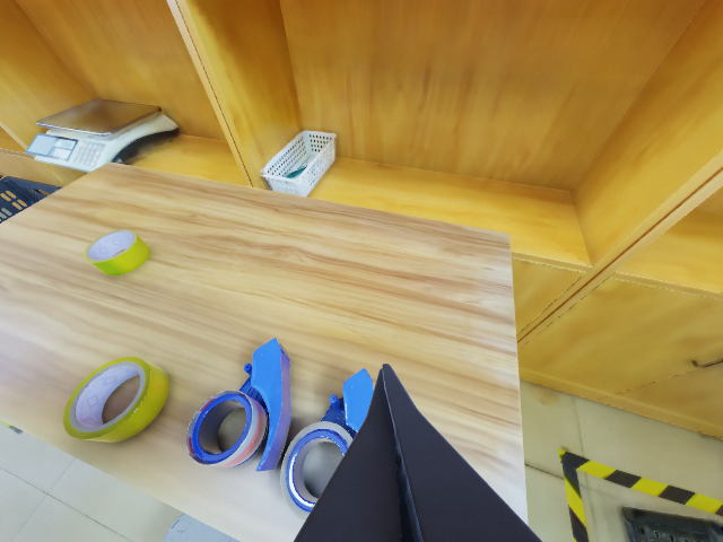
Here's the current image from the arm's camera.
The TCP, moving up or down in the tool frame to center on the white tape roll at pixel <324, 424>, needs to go 21cm down.
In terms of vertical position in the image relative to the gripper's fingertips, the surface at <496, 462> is further down.
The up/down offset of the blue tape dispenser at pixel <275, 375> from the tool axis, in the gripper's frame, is 17cm down.
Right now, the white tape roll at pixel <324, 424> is 26cm from the gripper tips.
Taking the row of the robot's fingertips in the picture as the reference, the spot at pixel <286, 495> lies below it.
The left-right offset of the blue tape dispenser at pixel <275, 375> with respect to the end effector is 13cm to the left.
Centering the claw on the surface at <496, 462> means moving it 16cm to the right and 26cm down.
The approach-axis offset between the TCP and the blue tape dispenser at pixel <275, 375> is 16cm.
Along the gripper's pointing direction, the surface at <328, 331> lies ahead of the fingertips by 27cm.
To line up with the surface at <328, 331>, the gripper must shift left.
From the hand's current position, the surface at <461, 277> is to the right.
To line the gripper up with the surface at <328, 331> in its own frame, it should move 7cm to the left and 18cm down.
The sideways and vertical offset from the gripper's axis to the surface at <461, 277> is 18cm to the right and 13cm down.
